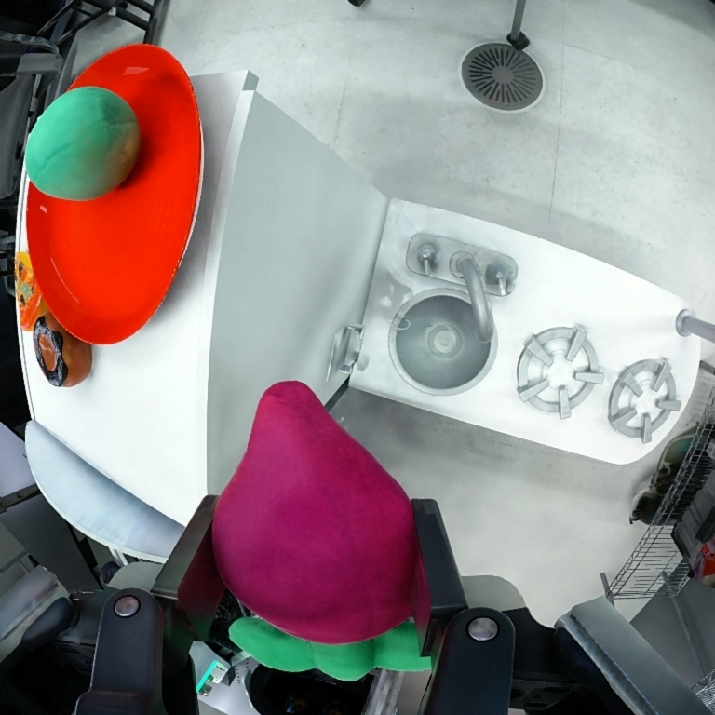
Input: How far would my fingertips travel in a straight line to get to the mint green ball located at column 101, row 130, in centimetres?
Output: ~18.5 cm
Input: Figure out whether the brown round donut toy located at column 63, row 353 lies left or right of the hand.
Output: left
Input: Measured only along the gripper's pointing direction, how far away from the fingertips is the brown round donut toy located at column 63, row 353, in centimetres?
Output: ~10.3 cm
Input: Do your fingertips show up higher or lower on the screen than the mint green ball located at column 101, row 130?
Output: lower
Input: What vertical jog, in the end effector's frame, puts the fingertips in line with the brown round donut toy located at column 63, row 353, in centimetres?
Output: up: 2.0 cm
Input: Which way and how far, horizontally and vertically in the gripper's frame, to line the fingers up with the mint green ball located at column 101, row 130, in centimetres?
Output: left: 10.8 cm, up: 13.8 cm
